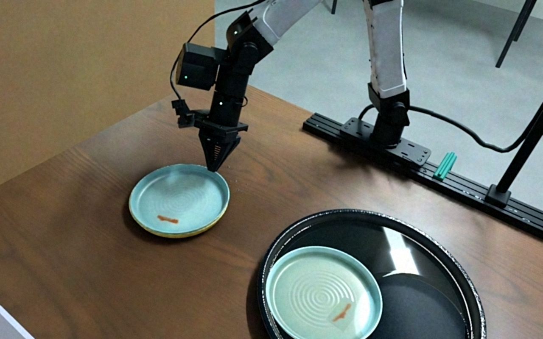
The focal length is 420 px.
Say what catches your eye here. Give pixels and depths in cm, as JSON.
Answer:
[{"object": "light blue plate", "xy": [366, 303], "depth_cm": 67.9}]

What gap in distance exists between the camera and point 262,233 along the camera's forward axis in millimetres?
781

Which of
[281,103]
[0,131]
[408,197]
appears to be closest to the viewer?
[0,131]

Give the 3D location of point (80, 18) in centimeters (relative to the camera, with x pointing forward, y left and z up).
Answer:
(80.9, 36.4, 28.7)

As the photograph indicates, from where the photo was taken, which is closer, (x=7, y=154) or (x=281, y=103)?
(x=7, y=154)

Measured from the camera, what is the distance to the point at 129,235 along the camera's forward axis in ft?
2.471

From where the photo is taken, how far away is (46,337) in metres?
0.604

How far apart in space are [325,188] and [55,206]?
1.721ft

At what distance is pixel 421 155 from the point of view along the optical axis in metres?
0.922

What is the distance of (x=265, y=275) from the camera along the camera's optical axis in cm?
68.4

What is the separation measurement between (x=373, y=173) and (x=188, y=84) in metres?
0.447

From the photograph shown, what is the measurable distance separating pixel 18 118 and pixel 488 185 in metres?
2.037

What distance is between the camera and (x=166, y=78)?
42.24 inches

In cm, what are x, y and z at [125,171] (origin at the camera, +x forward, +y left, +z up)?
(87.7, 30.2, -0.4)

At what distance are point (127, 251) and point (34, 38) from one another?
41.3 centimetres

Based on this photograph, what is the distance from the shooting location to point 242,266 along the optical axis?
72.2 cm

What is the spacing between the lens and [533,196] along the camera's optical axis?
2.073 meters

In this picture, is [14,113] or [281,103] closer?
[14,113]
